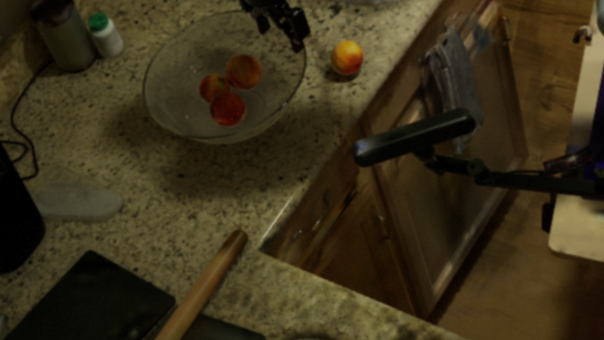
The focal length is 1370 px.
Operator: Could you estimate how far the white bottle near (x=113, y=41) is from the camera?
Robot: 262 centimetres or so.
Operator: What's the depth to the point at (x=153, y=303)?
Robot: It's about 226 centimetres away.
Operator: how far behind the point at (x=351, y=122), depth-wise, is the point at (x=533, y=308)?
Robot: by 73 centimetres
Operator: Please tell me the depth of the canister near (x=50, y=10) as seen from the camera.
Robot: That's 256 centimetres.
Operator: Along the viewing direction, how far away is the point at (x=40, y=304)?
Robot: Depth: 231 centimetres.
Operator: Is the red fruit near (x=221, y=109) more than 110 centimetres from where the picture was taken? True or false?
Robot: true
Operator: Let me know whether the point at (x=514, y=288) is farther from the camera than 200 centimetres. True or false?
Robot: true
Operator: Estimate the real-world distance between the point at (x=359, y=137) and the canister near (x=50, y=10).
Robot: About 62 centimetres.
